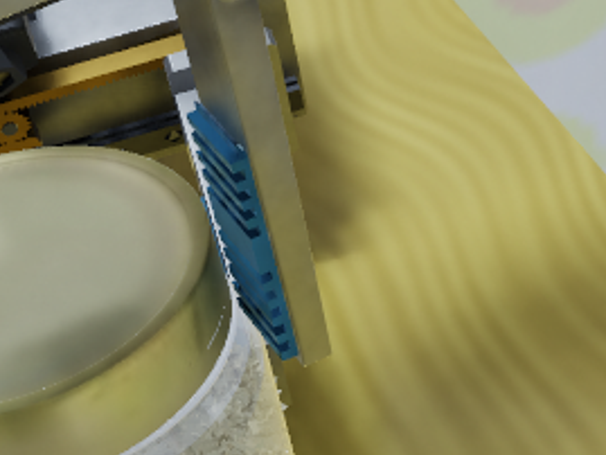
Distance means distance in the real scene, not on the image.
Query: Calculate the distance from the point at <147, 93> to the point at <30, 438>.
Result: 16.2 cm
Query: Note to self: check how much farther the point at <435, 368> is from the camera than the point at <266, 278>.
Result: 13.4 cm
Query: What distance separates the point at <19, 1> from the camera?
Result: 30.1 cm
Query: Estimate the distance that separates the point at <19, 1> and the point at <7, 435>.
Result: 8.9 cm
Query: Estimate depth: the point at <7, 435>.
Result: 35.6 cm
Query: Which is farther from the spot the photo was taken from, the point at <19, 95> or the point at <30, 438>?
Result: the point at <19, 95>
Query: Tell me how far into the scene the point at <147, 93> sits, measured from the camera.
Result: 50.3 cm
